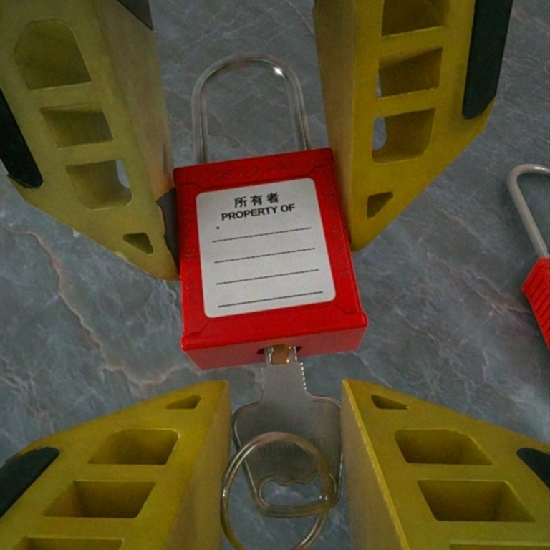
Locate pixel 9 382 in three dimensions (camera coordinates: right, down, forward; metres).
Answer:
(-0.106, 0.043, 0.193)

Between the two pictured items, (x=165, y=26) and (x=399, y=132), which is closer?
(x=399, y=132)

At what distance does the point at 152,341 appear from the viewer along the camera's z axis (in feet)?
0.650

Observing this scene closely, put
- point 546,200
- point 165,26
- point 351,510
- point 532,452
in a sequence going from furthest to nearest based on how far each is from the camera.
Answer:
point 165,26, point 546,200, point 351,510, point 532,452

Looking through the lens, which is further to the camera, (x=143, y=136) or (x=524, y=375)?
(x=524, y=375)

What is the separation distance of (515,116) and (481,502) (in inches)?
9.10

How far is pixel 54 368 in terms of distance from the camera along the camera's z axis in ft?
0.639

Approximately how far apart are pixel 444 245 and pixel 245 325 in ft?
0.463

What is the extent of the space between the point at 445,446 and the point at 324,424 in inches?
1.18

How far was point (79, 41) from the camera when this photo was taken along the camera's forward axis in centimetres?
7.6

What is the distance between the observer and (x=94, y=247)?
22.0 cm

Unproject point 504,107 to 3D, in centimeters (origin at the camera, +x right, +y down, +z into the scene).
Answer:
(11.6, -8.4, 24.5)

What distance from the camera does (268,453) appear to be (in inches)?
3.77

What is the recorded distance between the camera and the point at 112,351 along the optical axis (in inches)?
7.75

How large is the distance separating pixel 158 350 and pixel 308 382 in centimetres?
6.1

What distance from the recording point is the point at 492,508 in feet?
0.200

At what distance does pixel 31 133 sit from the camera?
0.278ft
